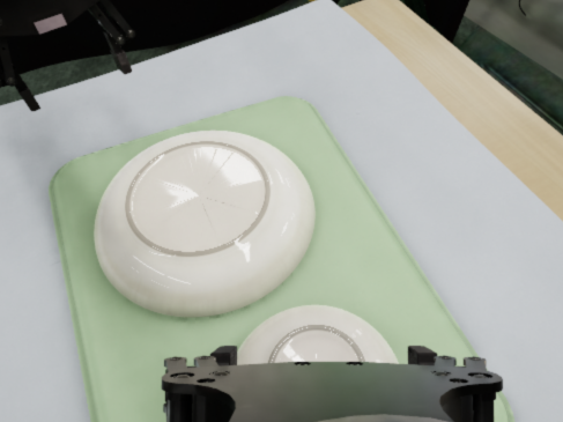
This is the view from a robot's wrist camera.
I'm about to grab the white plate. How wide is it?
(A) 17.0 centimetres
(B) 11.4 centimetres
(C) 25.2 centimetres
A

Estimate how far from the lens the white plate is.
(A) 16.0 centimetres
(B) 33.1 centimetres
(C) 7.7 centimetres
B

